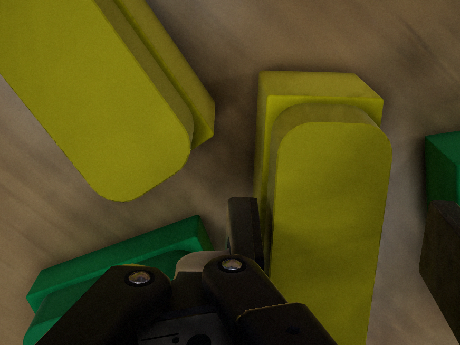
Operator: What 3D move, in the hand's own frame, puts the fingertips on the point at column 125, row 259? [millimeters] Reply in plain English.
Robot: To get to the point at column 125, row 259: 65mm left, 23mm down and 26mm forward.
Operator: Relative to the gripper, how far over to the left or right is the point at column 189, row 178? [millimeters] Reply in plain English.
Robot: About 44mm left.
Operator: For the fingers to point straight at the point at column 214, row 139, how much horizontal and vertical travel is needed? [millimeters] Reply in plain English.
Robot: Needs 36mm left and 12mm up to point at the point at column 214, row 139.
